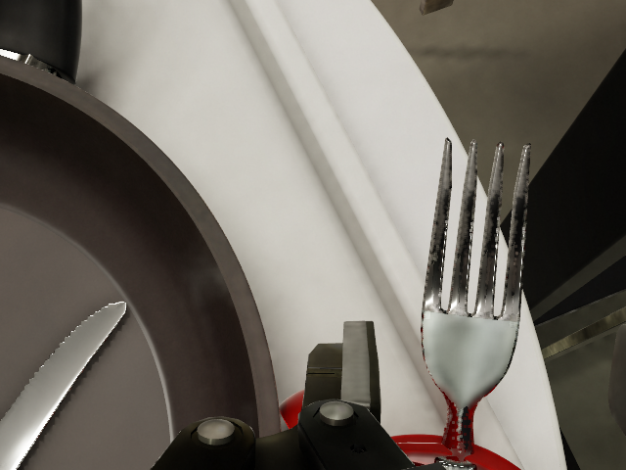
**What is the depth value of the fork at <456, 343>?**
About 190 mm from the camera.

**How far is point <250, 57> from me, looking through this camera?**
336 mm from the camera.

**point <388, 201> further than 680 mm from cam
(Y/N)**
N

